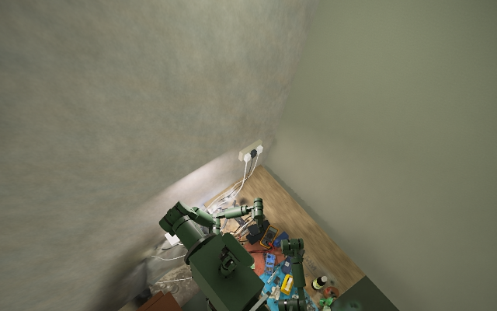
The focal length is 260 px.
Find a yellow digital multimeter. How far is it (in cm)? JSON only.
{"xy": [272, 232], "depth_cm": 180.7}
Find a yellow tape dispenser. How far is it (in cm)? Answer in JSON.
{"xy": [289, 282], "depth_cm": 161.5}
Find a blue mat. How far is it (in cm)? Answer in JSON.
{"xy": [265, 277], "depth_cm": 167.2}
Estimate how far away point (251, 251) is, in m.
1.768
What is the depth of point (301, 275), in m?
1.351
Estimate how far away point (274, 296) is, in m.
1.594
